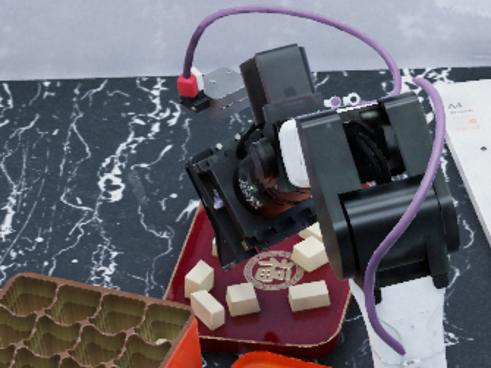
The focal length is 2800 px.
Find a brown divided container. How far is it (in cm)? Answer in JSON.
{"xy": [50, 351], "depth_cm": 247.9}
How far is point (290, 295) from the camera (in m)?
2.531
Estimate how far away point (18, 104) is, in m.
2.805
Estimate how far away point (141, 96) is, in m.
2.806
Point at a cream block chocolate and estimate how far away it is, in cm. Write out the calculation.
Location: (312, 251)
Endpoints: (302, 240), (315, 268)
Size in pixels = √((315 - 302)² + (268 - 240)²) = 31 px
Real size ≈ 3.0 cm
Depth = focal length × real size / size in pixels = 2800 × 3.0 / 31 = 271.0 cm
